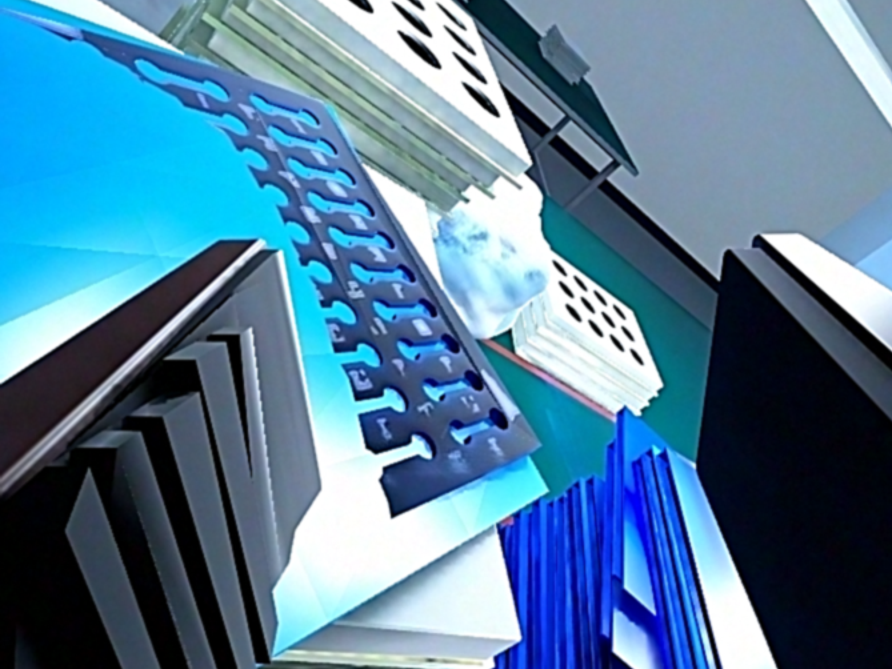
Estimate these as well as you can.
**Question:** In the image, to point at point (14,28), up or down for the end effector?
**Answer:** Up.

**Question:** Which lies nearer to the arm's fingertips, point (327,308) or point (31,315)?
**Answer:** Point (31,315).

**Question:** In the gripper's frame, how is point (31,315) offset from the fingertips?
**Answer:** Left by 12.4 centimeters / down by 4.0 centimeters / forward by 9.8 centimeters.

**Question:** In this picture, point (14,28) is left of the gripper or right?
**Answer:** Left.

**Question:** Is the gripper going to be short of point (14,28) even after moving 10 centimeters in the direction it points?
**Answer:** Yep.

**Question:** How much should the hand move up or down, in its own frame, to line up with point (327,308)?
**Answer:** Down by 8.0 centimeters.

